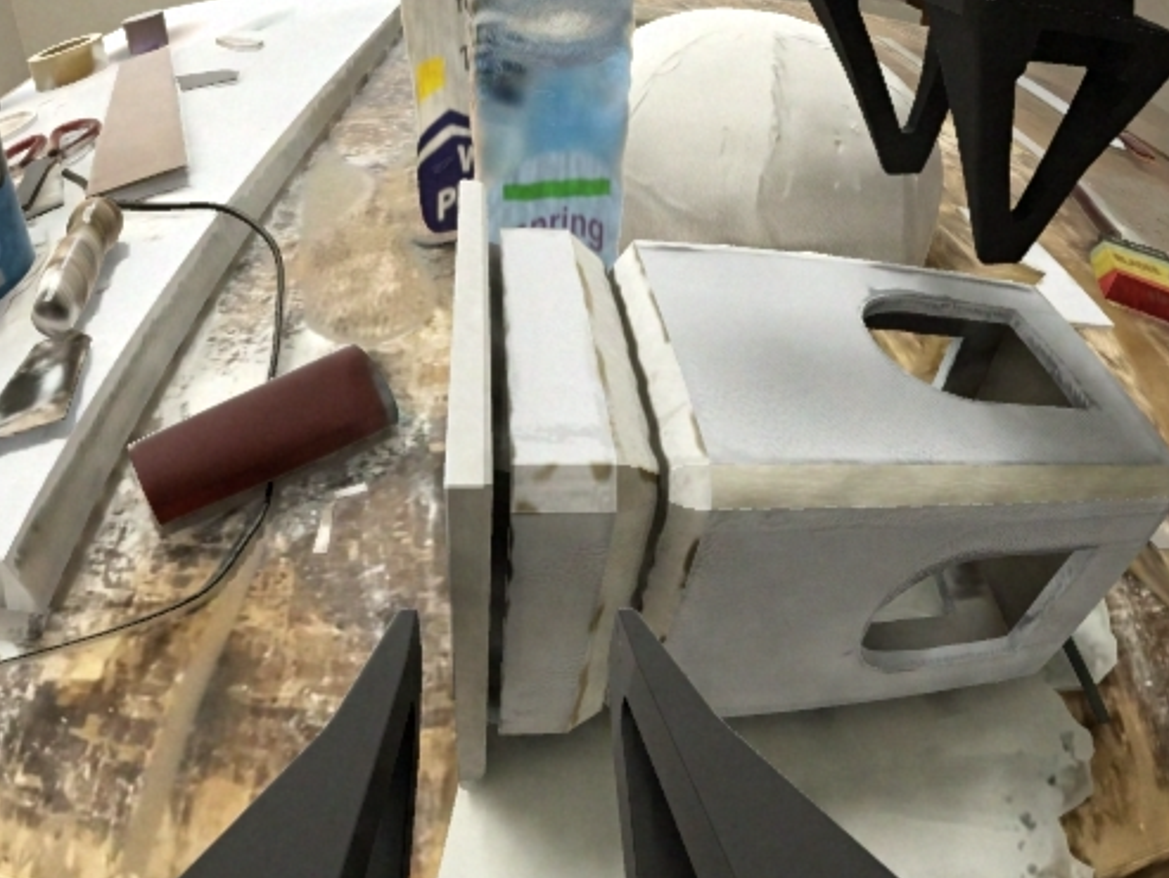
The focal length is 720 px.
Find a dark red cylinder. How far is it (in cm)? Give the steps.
Position in the image: (209, 442)
Opposite edges: (142, 488), (384, 379)
Apparent span = sqrt((384 - 142)^2 + (488 - 379)^2) = 265 px
Real span ≈ 10.4 cm
Depth = focal length * real span / apparent span = 720 * 10.4 / 265 = 28.3 cm
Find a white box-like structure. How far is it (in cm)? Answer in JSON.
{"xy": [750, 442], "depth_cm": 13.7}
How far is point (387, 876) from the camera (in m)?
0.097
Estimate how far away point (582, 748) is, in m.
0.202
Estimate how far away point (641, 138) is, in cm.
34.1
